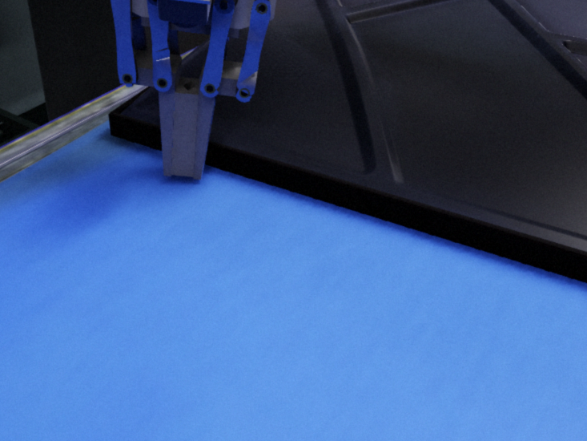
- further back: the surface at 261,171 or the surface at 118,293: The surface at 261,171.
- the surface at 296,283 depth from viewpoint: 14.1 inches.
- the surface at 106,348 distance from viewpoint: 12.4 inches.
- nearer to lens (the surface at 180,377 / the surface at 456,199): The surface at 180,377.
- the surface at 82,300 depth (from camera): 13.4 inches.
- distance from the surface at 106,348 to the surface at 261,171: 6.0 inches.
